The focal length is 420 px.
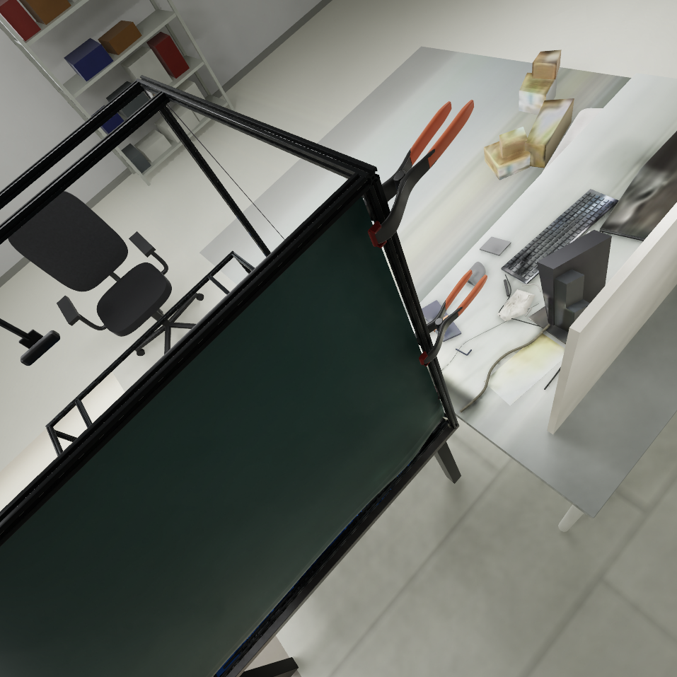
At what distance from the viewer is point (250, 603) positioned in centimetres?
105.4

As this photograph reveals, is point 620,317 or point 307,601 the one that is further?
point 307,601

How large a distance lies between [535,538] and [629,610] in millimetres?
370

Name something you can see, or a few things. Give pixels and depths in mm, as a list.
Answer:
- crumpled wrapper (526, 298): 1484 mm
- keyboard (569, 228): 1571 mm

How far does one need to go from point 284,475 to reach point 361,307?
38.1cm

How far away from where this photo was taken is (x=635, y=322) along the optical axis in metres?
1.185

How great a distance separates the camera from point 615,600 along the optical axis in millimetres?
1567

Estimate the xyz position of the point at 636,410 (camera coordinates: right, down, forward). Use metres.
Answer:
(0.868, 0.211, 1.216)

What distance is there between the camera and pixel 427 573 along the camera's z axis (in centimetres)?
181.7

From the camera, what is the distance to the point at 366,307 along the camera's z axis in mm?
723

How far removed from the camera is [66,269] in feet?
8.557

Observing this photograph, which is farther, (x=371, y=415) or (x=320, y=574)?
(x=320, y=574)

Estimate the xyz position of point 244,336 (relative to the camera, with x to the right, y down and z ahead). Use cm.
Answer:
(-12.7, -0.3, 56.8)

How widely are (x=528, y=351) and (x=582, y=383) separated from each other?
310 millimetres

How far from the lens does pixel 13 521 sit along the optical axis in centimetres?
45.3

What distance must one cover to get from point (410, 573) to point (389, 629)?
0.232 meters

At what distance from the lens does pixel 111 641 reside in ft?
2.417

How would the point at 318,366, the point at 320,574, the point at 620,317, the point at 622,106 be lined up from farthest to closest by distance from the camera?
1. the point at 622,106
2. the point at 320,574
3. the point at 620,317
4. the point at 318,366
